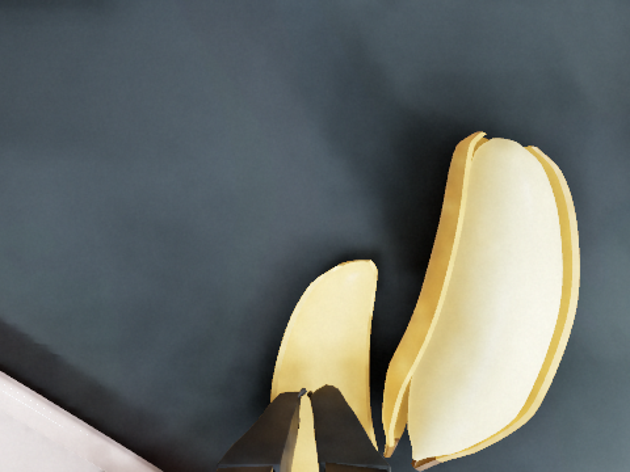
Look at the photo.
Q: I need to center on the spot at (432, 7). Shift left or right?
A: right
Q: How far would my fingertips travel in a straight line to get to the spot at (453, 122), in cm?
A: 8.8 centimeters
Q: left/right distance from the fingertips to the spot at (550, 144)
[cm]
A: right 7.4 centimeters
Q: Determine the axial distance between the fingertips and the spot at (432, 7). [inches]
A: 2.1 inches
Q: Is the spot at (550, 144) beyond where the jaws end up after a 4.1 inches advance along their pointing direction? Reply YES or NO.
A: NO
